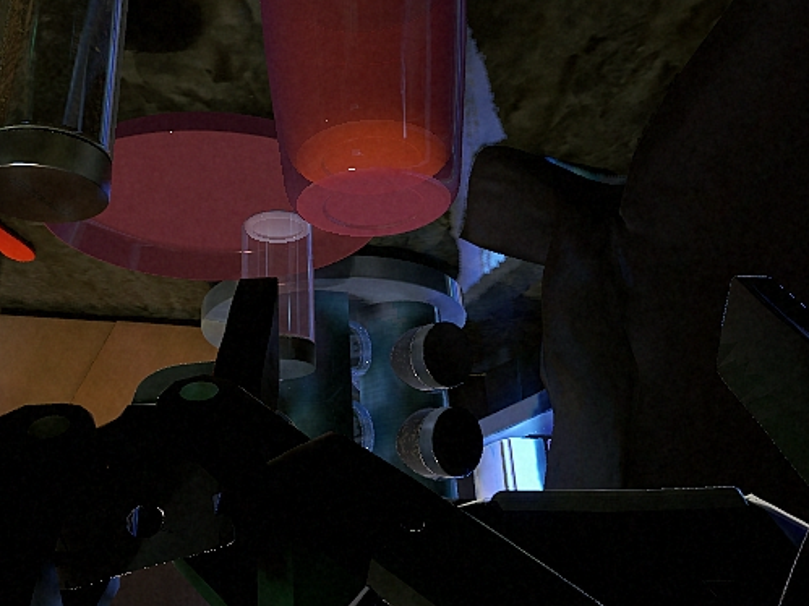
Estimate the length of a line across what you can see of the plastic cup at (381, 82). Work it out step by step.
Actual size ≈ 6.6 cm
Endpoints: (269, 82), (464, 82)
Apparent size = 464 - 269 = 195 px
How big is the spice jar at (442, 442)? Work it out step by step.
Actual size ≈ 5.5 cm
Endpoints: (397, 442), (483, 442)
Apparent size = 483 - 397 = 86 px
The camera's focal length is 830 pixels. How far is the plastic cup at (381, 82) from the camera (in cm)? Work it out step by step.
Depth = focal length × actual size / apparent size = 830 × 6.6 / 195 = 28.1 cm
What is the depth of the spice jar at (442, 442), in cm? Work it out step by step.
Depth = focal length × actual size / apparent size = 830 × 5.5 / 86 = 53.1 cm
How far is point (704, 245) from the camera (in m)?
0.447
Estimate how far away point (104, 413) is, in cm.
61.8
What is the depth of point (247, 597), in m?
0.108
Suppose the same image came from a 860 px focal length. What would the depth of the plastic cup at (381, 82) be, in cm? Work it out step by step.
Depth = focal length × actual size / apparent size = 860 × 6.6 / 195 = 29.1 cm
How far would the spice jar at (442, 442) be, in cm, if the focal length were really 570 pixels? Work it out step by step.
Depth = focal length × actual size / apparent size = 570 × 5.5 / 86 = 36.5 cm
